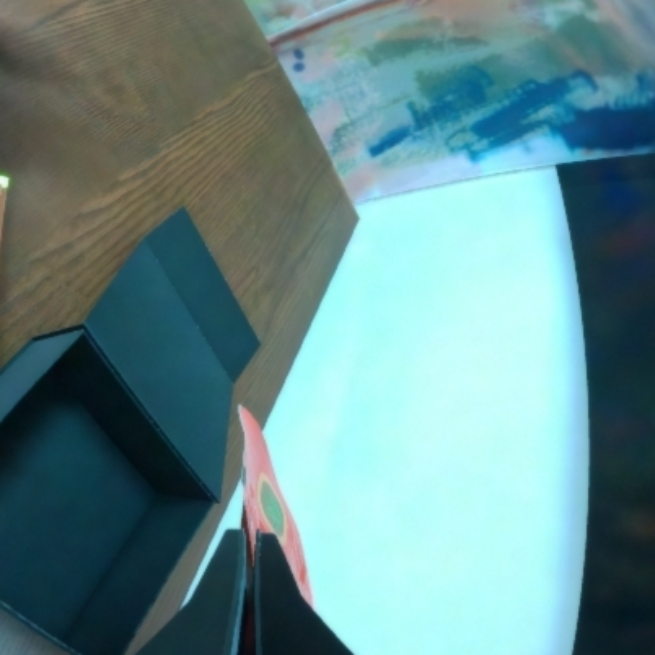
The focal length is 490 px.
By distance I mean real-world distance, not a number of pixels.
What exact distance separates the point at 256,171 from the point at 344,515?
46.6cm

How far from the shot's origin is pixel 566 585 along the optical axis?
14.77 inches

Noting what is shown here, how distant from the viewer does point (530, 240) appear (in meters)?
0.798

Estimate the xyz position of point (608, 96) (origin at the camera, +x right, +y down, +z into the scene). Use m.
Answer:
(0.569, -0.474, 0.803)

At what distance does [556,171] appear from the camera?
3.083 ft

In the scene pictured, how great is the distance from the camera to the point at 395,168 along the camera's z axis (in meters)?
1.088

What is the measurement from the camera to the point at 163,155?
500mm

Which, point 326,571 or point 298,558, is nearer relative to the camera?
point 298,558

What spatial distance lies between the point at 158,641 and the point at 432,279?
0.801 meters

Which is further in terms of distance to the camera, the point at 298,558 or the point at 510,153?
the point at 510,153

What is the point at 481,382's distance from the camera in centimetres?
61.2

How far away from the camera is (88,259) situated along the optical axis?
40.4cm

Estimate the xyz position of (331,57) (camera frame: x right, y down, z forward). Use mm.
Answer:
(21, -573, 933)

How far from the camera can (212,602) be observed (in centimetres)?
7.7

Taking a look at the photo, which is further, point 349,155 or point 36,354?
point 349,155

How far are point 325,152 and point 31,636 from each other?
829 mm

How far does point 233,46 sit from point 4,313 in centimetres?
52.9
